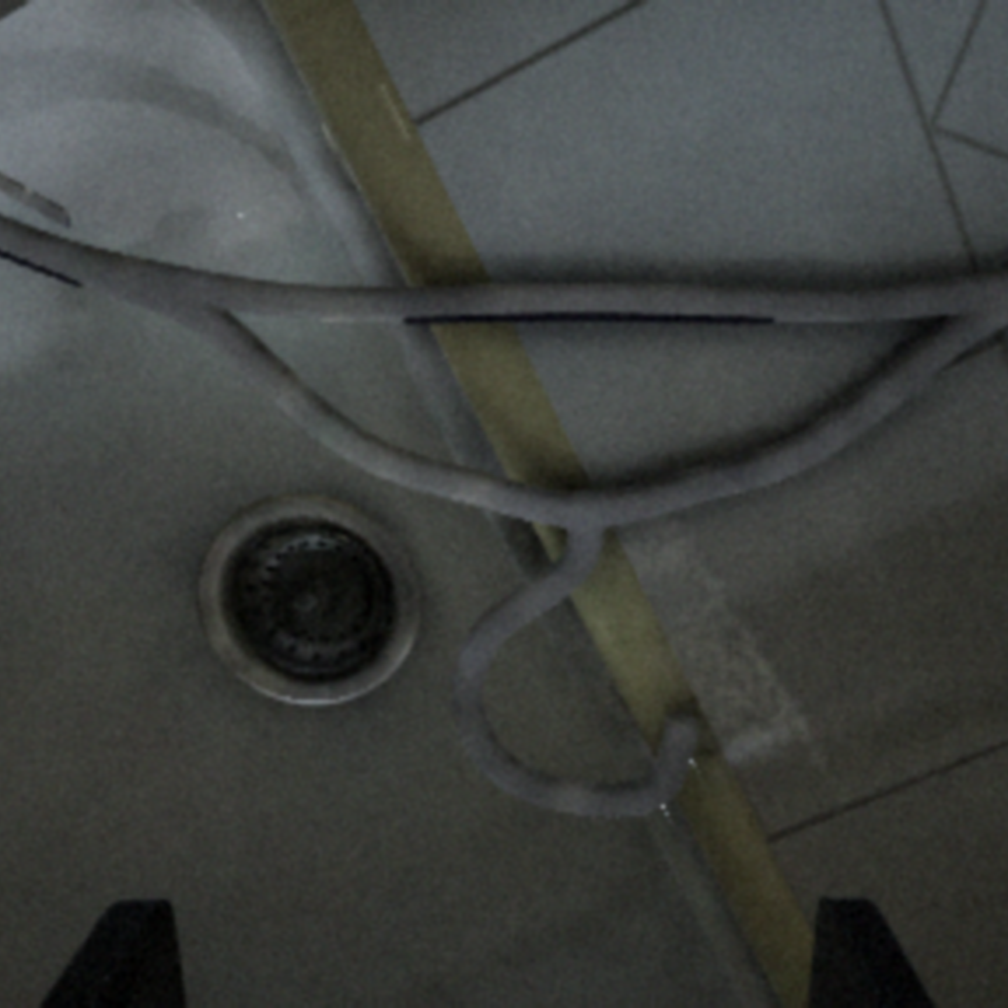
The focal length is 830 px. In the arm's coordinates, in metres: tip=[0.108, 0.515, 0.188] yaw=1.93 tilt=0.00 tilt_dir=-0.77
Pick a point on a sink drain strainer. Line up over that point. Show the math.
Sink drain strainer: pixel (302, 586)
Going straight down, the gripper lands at: (509, 630)
Gap right in the picture ~ -0.113 m
Gap up in the picture ~ -0.064 m (measured in the arm's xy plane; from this camera angle, the point appears above the landing spot)
Picture right, in the arm's axes = (cos(yaw), sin(yaw)) = (cos(1.93), sin(1.93)) = (-0.352, 0.936)
Picture up, in the arm's axes = (-sin(yaw), cos(yaw)) = (-0.936, -0.352)
Move = gap right * picture right + gap up * picture up = -0.113 * (-0.352, 0.936) + (-0.064) * (-0.936, -0.352) = (0.100, -0.083) m
New position = tip + move = (0.108, 0.515) + (0.100, -0.083) = (0.208, 0.432) m
Distance to move = sqrt(0.100**2 + (-0.083)**2) = 0.130 m
Lined up before moving (within 0.02 m)? 0.130 >= 0.02, so no
